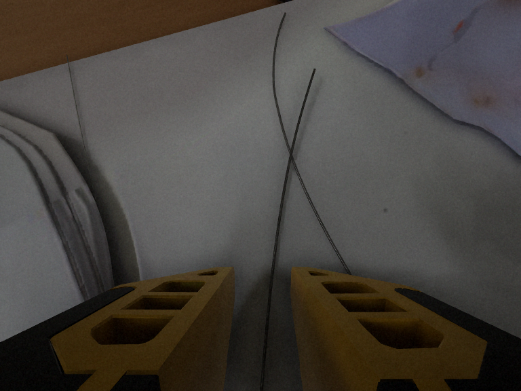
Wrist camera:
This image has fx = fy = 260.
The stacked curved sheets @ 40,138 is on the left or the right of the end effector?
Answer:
left
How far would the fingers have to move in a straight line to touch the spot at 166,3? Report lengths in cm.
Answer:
18.7
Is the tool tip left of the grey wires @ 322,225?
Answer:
yes
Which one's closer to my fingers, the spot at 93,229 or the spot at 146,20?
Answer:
spot at 93,229
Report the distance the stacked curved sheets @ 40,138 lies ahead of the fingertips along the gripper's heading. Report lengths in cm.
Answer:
4.3
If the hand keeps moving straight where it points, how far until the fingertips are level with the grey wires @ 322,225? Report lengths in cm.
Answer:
2.3
